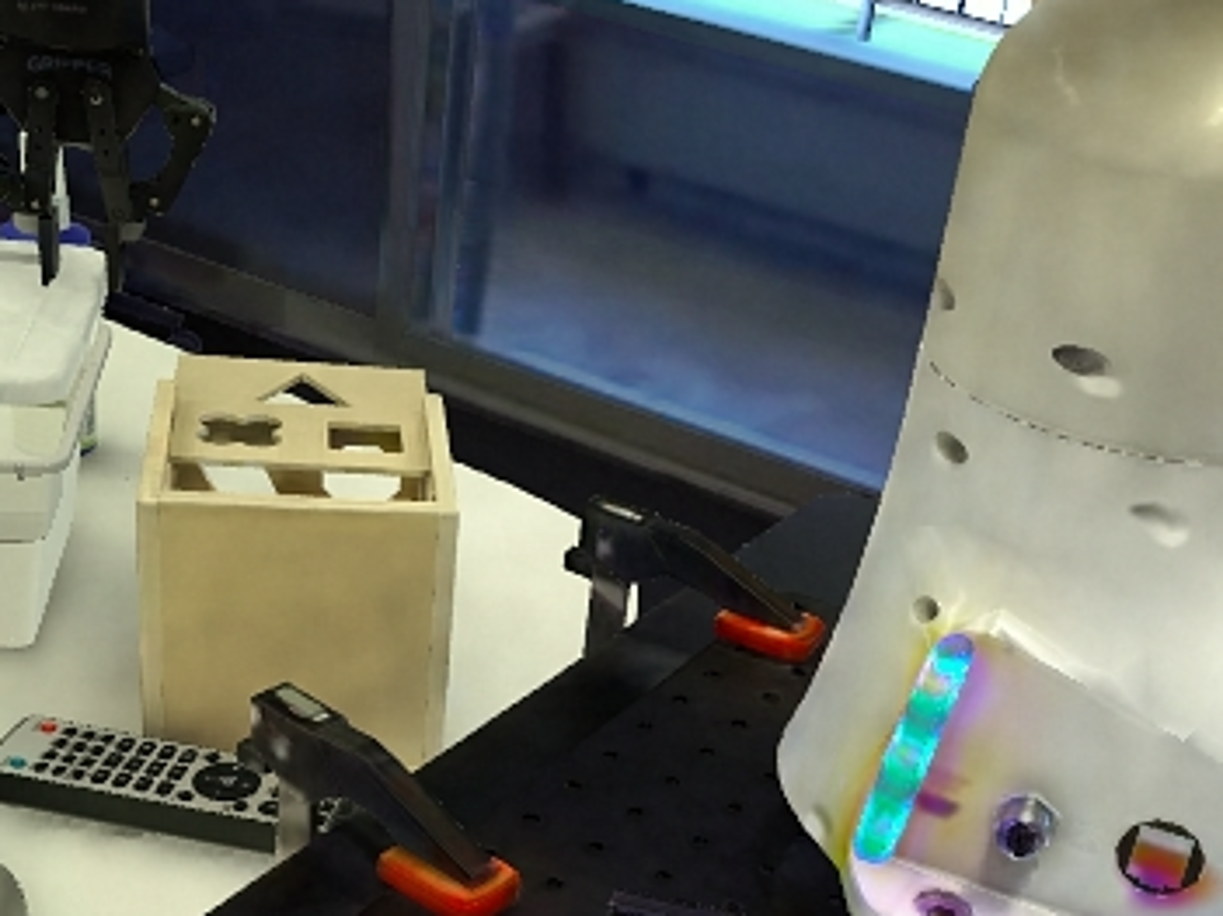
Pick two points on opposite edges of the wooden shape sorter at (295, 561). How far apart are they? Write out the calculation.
Actual size ≈ 14.0 cm
Opposite edges: (136, 551), (455, 573)
Apparent size = √((455 − 136)² + (573 − 551)²) = 320 px
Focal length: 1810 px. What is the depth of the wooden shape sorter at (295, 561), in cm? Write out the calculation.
Distance = focal length × actual size / apparent size = 1810 × 14.0 / 320 = 79.2 cm
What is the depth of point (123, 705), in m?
0.900
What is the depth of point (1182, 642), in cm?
46.9
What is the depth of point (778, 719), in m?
0.682
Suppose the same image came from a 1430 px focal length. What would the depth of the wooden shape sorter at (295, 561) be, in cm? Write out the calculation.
Distance = focal length × actual size / apparent size = 1430 × 14.0 / 320 = 62.6 cm
